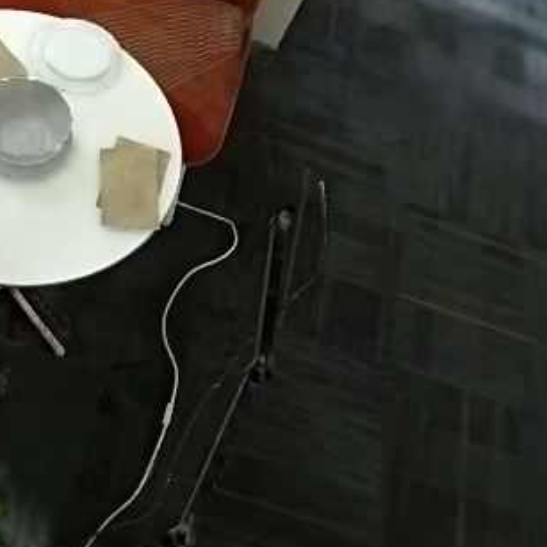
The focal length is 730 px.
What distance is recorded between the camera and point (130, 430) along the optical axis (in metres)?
1.853

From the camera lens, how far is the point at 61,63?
1.364 metres

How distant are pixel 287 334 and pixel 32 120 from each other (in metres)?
1.072

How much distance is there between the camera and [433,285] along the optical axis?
2403 millimetres

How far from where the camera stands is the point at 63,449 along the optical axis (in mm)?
1056

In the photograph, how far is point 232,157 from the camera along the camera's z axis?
2.328 meters

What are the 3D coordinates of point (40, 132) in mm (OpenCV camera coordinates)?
(-432, -260, 1291)

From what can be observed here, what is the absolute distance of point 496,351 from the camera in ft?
7.817

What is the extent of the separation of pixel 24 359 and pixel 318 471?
3.640 ft

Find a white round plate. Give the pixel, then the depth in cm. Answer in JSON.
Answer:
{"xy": [57, 52], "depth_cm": 137.1}

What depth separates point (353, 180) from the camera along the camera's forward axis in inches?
97.18

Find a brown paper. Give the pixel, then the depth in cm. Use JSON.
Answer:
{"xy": [130, 168], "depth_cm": 132.9}

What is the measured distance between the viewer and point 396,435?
83.92 inches

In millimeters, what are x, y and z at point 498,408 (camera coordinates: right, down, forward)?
(656, 398, 2295)

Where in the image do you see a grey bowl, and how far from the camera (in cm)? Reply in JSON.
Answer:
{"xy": [4, 120], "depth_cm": 127.3}

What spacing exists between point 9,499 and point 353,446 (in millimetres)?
1225

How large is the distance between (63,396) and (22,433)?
0.266 ft

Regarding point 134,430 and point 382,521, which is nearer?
point 134,430
